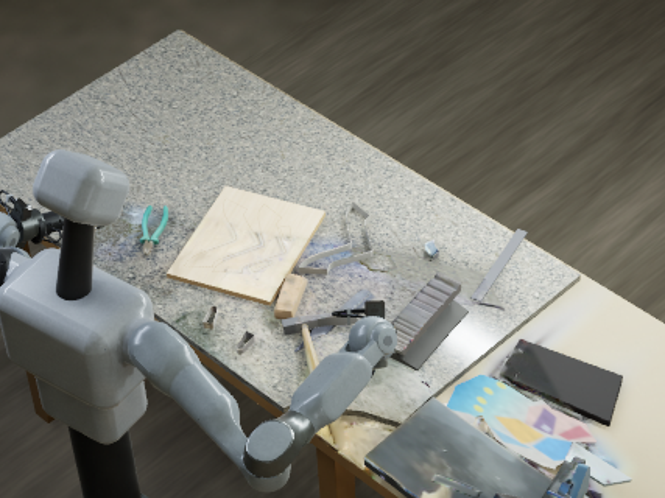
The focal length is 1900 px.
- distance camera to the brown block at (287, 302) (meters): 4.37
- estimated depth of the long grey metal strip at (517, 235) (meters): 4.54
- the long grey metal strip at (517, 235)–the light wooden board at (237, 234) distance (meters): 0.67
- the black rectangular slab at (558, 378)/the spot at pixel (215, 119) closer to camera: black rectangular slab at (558, 378)
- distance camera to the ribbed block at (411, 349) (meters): 4.27
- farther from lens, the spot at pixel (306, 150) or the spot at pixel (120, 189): spot at pixel (306, 150)
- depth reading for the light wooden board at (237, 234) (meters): 4.57
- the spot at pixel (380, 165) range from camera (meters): 4.75
